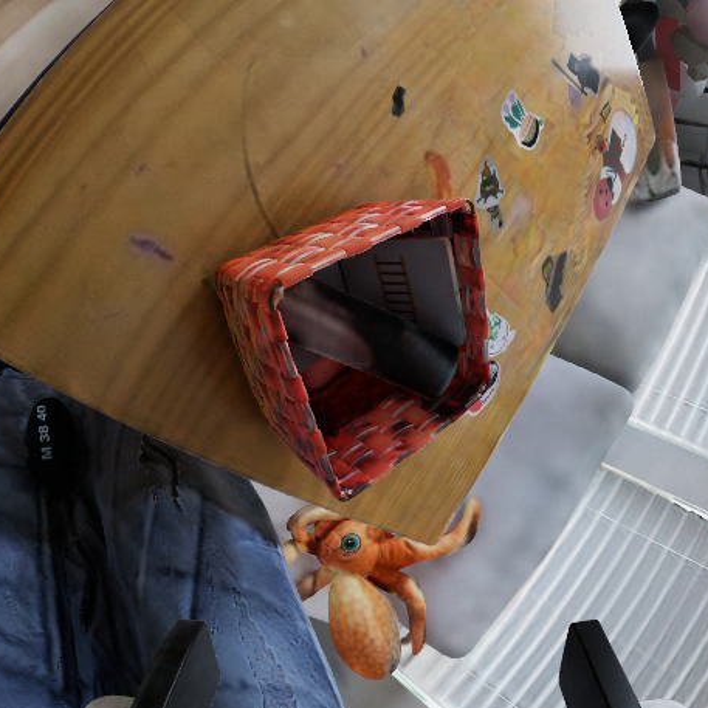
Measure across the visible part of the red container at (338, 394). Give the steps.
Physical span ≈ 14.1 cm
Edge pixels: (254, 394), (484, 296)
Span in pixels = √((484 - 254)² + (394 - 296)²) = 250 px
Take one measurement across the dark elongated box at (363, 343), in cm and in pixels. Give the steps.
Physical span ≈ 3.7 cm
Edge pixels: (353, 366), (379, 308)
Span in pixels = √((379 - 353)² + (366 - 308)²) = 64 px
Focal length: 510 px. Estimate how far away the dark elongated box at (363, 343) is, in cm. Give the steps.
Depth = focal length × physical span / span in pixels = 510 × 3.7 / 64 = 29.5 cm
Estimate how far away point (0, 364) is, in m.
0.586
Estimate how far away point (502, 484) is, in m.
1.230
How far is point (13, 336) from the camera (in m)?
0.191
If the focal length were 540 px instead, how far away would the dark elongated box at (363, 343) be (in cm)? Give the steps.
Depth = focal length × physical span / span in pixels = 540 × 3.7 / 64 = 31.2 cm
